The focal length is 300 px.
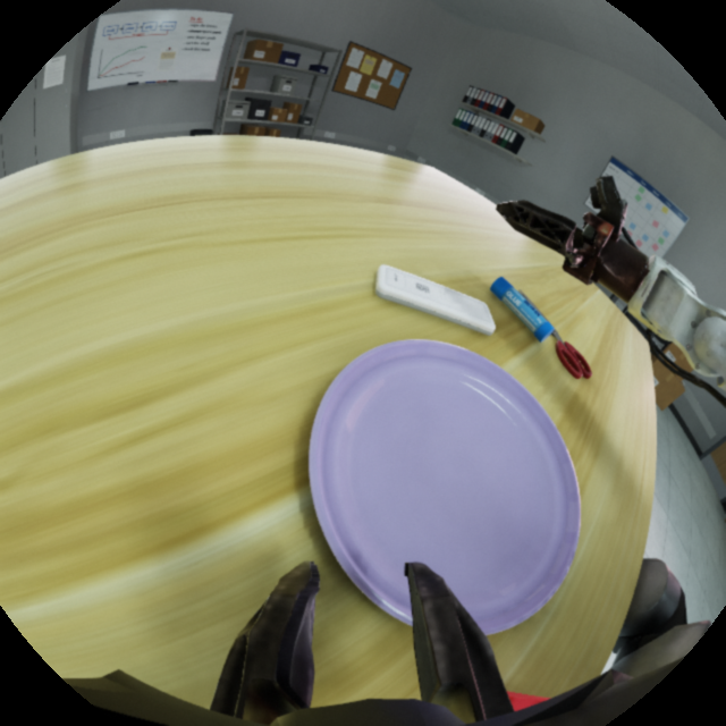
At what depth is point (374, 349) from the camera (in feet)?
0.629

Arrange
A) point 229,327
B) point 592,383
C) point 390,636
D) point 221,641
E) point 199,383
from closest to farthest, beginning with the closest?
point 221,641 → point 390,636 → point 199,383 → point 229,327 → point 592,383

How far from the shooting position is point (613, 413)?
297mm

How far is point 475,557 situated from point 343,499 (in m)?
0.086

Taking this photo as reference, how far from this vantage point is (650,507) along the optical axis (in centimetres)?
20.8

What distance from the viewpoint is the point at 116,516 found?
0.315 ft

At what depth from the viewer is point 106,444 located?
0.376ft

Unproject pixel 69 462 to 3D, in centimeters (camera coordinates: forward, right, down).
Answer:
(9.8, -15.5, 5.2)

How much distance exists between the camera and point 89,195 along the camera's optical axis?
25.6 centimetres

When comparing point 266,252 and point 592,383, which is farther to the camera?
point 592,383

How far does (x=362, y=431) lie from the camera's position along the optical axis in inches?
6.75

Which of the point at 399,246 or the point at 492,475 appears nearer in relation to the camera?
the point at 492,475

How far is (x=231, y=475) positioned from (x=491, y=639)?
0.171m

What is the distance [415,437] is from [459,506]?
5.1cm

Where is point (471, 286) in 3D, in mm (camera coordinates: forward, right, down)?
(361, 139, -98)

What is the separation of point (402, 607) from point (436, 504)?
2.54 inches

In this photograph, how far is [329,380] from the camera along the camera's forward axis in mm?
193
